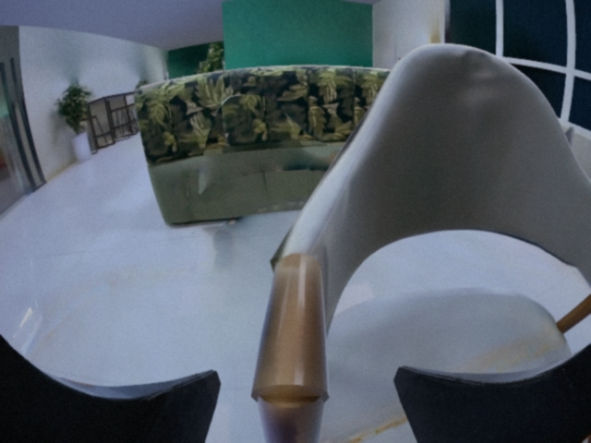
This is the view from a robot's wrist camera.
Measure how far the point at (533, 93) and the point at (387, 391) are from each other. In cm, please.
Answer:
44.9cm
Range to the point at (396, 301), in cm?
Answer:
36.5cm
Calculate the distance from the point at (445, 403) to the point at (425, 207). In cm, please.
Answer:
30.4cm
Out of the point at (445, 403) and the point at (387, 391), which is closer in?
Answer:
the point at (445, 403)
How far into the scene is the point at (425, 207), counting from the camera, in cm?
Answer:
32.4cm
Is the point at (413, 411) nearer to the camera than the point at (330, 269), or the other way round?
Answer:
the point at (413, 411)
Estimate how far from the lens the point at (533, 93) is. In cm, please.
Answer:
22.0cm
